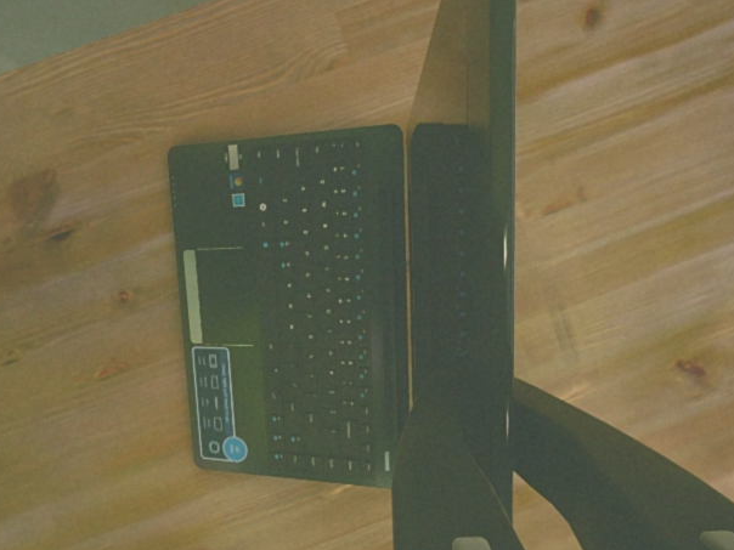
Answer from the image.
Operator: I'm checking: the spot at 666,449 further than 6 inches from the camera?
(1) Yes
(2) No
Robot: (1) Yes
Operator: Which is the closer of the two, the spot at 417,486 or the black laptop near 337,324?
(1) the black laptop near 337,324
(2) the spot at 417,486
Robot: (2) the spot at 417,486
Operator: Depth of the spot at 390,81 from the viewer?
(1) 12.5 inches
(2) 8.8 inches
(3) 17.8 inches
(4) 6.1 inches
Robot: (1) 12.5 inches
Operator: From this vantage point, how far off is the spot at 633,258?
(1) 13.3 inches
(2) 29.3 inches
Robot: (1) 13.3 inches
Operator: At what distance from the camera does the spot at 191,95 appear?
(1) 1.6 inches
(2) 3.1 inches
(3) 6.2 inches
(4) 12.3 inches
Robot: (4) 12.3 inches
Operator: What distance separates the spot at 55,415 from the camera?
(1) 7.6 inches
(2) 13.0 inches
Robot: (2) 13.0 inches
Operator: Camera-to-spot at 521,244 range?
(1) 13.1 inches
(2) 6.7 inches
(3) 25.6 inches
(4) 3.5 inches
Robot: (1) 13.1 inches
